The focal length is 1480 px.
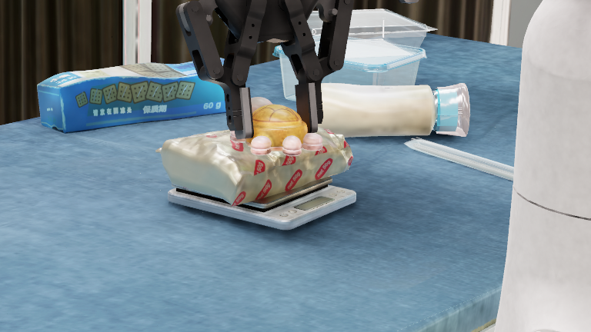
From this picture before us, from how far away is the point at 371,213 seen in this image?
1.211 metres

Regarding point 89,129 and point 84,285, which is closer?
point 84,285

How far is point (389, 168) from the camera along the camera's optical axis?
1339 mm

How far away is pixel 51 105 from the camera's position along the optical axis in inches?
56.36

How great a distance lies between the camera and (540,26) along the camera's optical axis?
28.25 inches

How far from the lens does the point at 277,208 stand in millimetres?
1183

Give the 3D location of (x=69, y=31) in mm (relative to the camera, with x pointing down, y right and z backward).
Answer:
(-159, -268, -1763)

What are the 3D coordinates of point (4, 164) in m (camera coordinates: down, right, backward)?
(-0.002, -0.259, -1.319)

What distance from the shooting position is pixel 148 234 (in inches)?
45.08

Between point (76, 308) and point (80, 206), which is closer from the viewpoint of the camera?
point (76, 308)

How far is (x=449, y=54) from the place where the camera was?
1.837m

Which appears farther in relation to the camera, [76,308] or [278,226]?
[278,226]

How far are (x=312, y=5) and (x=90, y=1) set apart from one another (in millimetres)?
743

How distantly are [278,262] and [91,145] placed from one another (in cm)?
35.6

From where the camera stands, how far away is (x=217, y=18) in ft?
6.366

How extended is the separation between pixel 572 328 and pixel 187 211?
54.3cm

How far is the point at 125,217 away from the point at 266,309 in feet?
0.728

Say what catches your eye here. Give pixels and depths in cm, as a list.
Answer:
- kitchen scale (316, 203): 119.9 cm
- clear plastic box (368, 24): 153.6 cm
- blue cookie package (122, 93): 145.4 cm
- clear wrapped straw (462, 159): 134.8 cm
- turtle toy (269, 137): 109.0 cm
